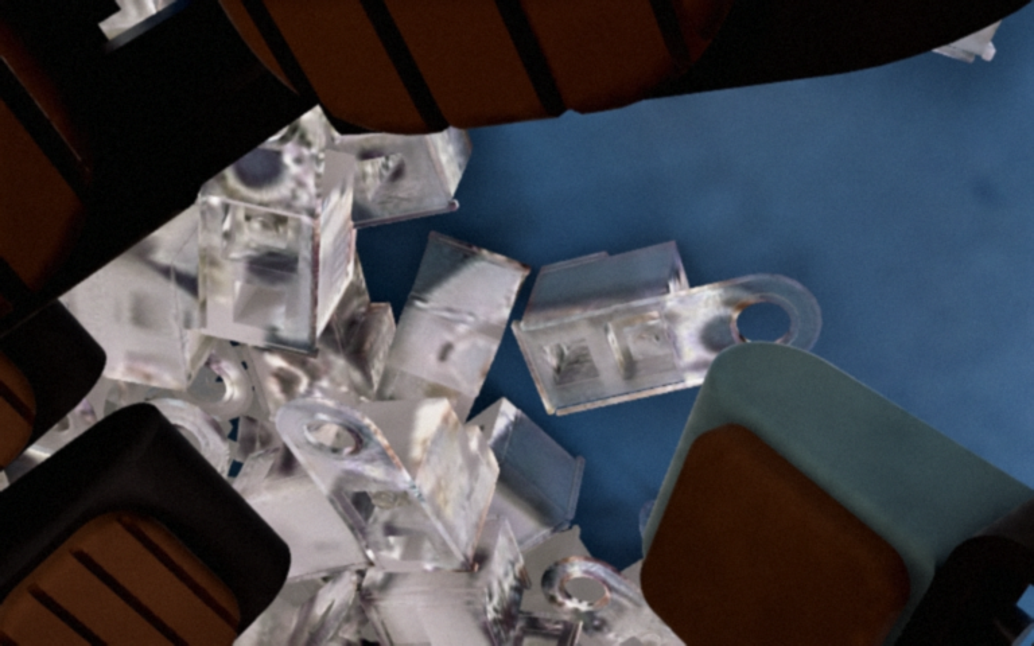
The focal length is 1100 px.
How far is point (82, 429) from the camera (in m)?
0.175
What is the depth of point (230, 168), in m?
0.143
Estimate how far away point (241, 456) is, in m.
0.204
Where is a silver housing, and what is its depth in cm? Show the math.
Pixel: (455, 280)
Edge pixels: (401, 314), (496, 349)
Apparent size = √((496 − 401)² + (349 − 314)²) = 101 px
Actual size ≈ 1.6 cm
Depth = focal length × actual size ÷ apparent size = 1100 × 1.6 ÷ 101 = 17.4 cm
